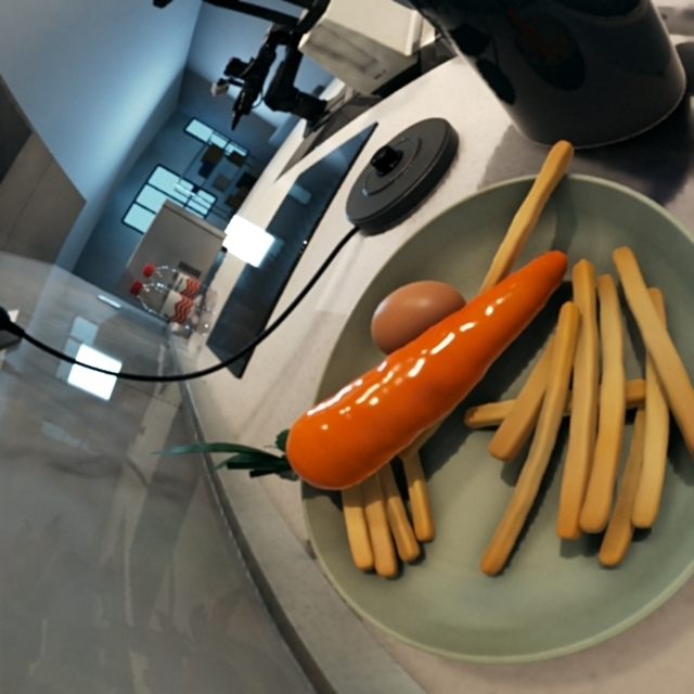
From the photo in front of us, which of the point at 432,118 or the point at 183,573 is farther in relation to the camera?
the point at 432,118

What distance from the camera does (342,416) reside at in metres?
0.13

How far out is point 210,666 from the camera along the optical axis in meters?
0.08

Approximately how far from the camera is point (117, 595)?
0.09 metres

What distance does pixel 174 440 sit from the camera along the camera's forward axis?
28.4 cm

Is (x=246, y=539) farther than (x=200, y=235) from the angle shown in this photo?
No

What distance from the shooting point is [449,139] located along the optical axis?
236 mm

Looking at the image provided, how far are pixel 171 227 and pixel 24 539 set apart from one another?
1.12 m

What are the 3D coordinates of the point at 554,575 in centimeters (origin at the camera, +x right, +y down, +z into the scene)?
(6.8, 7.5, 8.0)

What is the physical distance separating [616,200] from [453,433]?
119 mm

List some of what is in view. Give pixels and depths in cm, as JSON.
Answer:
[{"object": "orange carrot", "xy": [423, 368], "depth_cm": 12.4}, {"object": "yellow french fry", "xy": [578, 487], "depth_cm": 7.5}]

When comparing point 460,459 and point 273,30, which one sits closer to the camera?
point 460,459

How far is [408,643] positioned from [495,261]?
0.15m

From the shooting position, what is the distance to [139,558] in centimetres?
11.8

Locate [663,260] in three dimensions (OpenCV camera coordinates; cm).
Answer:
(11.0, -3.0, 8.1)

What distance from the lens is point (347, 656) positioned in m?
0.10

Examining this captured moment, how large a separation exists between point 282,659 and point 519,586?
0.328 ft

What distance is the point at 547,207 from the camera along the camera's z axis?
0.412 ft
